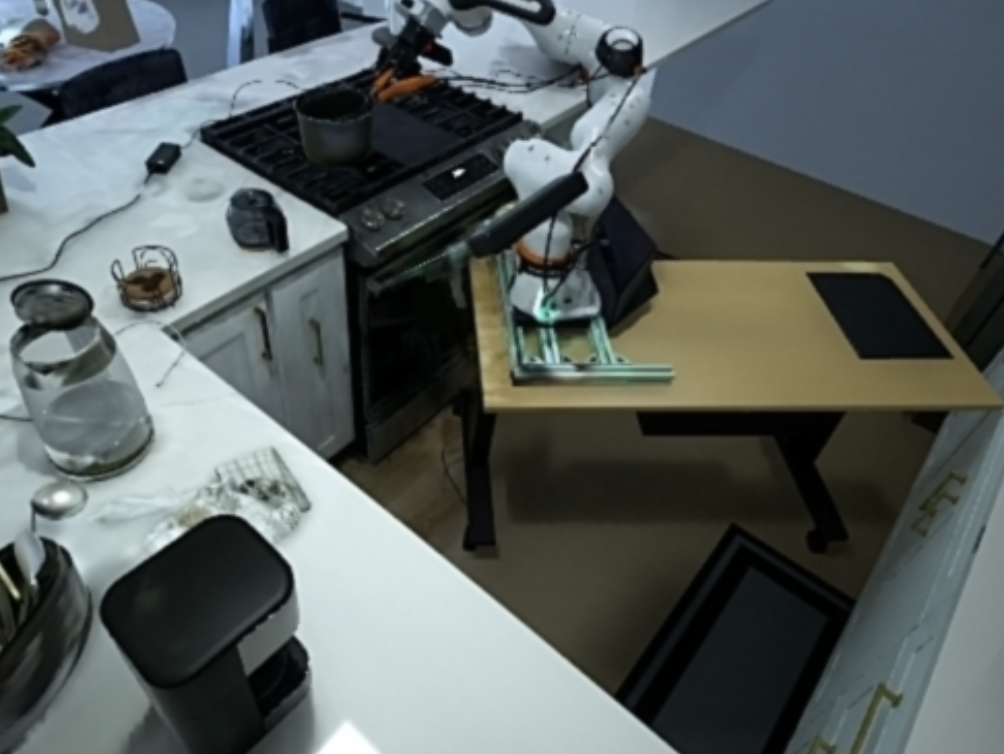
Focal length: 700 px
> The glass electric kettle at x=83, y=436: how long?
31 cm
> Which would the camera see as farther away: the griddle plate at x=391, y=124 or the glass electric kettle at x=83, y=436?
the griddle plate
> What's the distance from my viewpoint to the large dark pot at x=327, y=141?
165 cm
